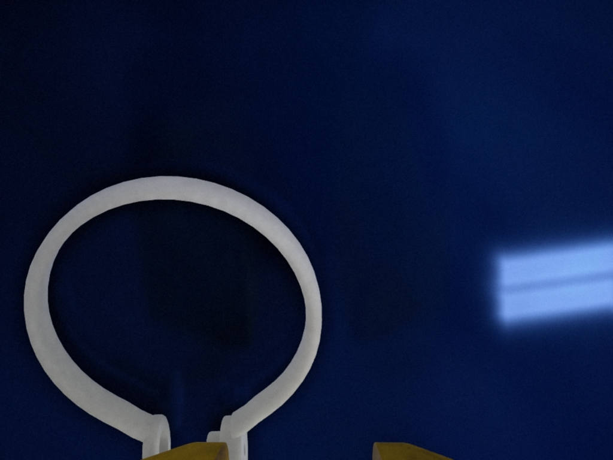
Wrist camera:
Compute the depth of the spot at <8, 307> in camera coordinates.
101 mm
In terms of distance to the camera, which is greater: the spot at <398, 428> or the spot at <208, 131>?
The spot at <398, 428>
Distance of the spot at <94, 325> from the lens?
103 mm
